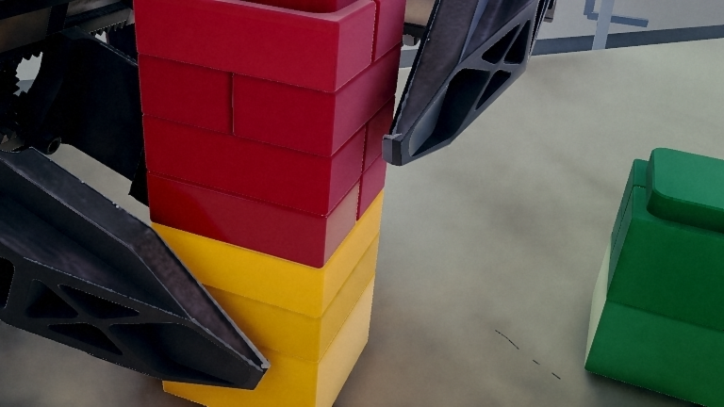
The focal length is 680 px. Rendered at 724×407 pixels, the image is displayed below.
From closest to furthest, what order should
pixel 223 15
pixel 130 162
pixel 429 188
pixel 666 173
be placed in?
pixel 223 15 < pixel 666 173 < pixel 130 162 < pixel 429 188

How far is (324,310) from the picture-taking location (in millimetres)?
112

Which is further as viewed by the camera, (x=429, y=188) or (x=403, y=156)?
(x=429, y=188)

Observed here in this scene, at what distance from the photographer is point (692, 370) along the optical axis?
138 mm

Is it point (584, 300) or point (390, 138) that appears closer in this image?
point (390, 138)

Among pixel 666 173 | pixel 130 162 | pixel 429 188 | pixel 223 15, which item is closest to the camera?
pixel 223 15

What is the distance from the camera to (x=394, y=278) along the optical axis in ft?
0.57

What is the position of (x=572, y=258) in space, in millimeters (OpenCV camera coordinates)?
(59, 15, 188)

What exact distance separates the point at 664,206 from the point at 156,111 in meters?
0.09

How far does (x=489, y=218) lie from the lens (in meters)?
0.20

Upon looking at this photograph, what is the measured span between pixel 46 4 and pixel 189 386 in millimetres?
77

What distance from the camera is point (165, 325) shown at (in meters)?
0.12

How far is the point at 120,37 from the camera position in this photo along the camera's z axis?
0.43 metres

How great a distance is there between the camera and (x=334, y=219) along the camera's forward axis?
10.5 cm

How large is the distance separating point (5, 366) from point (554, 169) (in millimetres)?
180

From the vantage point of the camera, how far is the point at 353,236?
4.63 inches

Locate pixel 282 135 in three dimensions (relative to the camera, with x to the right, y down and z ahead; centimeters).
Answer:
(-1.1, -1.0, 9.7)

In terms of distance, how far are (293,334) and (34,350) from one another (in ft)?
0.20

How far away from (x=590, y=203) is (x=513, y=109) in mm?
82

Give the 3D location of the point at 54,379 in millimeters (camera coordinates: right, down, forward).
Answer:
(-60, 34, 133)

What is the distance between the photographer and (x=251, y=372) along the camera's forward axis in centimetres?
11.3

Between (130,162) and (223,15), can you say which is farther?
(130,162)

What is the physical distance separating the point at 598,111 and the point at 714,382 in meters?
0.18
